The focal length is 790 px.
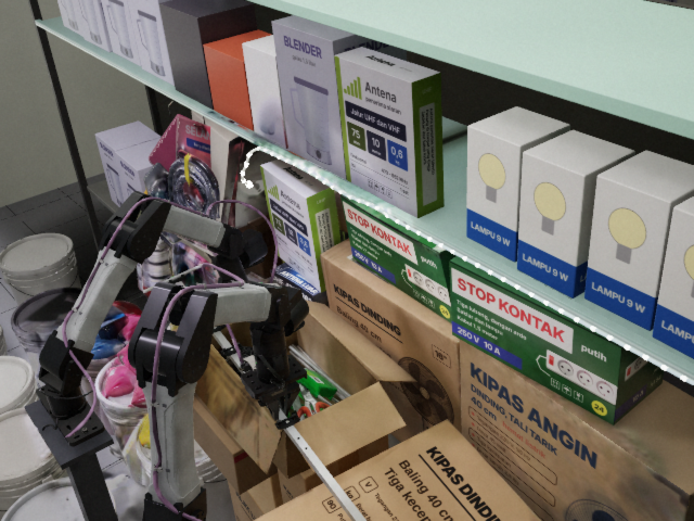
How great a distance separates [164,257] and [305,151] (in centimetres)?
88.5

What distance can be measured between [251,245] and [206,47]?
46.2 centimetres

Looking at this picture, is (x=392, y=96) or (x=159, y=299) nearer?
(x=159, y=299)

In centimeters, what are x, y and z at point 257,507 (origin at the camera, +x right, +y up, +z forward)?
(-21.4, -59.1, 190.4)

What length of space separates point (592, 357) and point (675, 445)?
6.75 inches

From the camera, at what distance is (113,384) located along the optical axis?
246.1 cm

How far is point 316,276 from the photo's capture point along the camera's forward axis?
1792 mm

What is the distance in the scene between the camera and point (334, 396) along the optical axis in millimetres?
1679

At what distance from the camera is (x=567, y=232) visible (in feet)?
3.647

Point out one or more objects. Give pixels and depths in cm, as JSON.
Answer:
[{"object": "slim antenna carton", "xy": [373, 100], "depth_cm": 135.9}, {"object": "shelf box", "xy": [183, 46], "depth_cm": 189.9}, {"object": "shelf carton", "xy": [254, 58], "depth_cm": 164.3}]

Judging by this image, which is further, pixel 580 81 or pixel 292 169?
pixel 292 169

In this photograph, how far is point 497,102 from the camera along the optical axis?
1.618 m

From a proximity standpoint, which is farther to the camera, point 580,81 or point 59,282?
point 59,282

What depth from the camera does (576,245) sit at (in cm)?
110.8

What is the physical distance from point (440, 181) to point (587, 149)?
0.322m

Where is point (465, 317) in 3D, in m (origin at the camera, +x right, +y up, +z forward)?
(0.198, -0.095, 1.326)

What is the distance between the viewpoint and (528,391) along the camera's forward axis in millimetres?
1274

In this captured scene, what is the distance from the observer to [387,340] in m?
1.641
